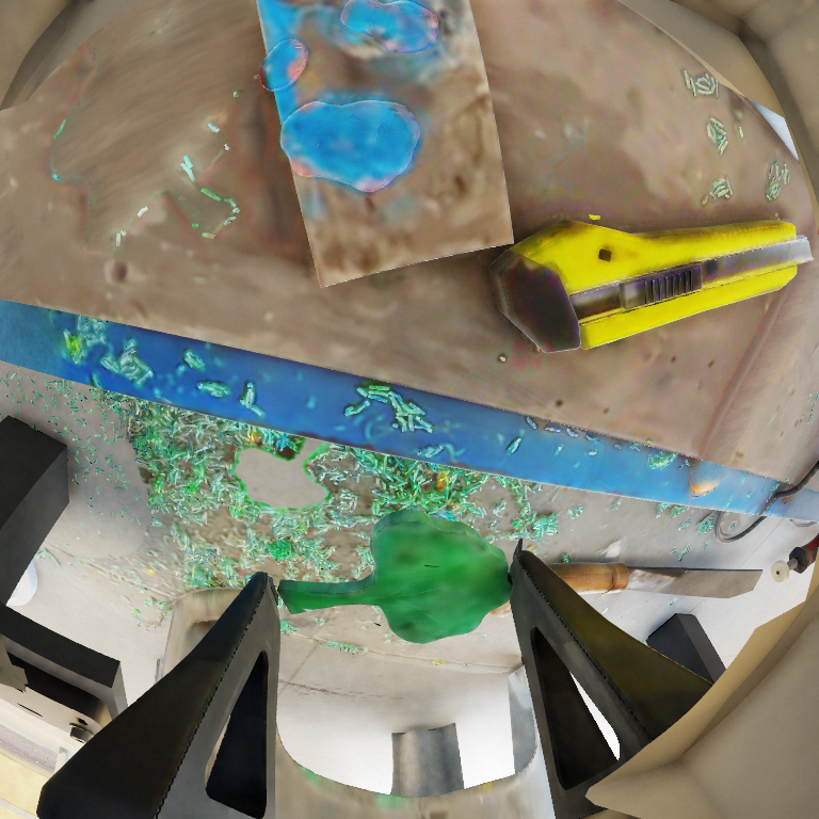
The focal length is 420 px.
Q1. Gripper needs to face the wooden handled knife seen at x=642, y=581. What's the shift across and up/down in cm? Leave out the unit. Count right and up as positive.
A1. [20.2, -17.6]

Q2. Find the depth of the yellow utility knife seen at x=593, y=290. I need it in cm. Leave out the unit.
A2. 12.3

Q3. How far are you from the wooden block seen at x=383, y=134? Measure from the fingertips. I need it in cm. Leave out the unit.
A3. 11.0

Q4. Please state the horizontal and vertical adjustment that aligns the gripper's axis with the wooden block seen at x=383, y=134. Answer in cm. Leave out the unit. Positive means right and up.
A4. [0.1, 10.2]

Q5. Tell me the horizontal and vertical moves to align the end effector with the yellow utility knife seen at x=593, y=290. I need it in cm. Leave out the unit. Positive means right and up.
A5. [6.8, 6.0]

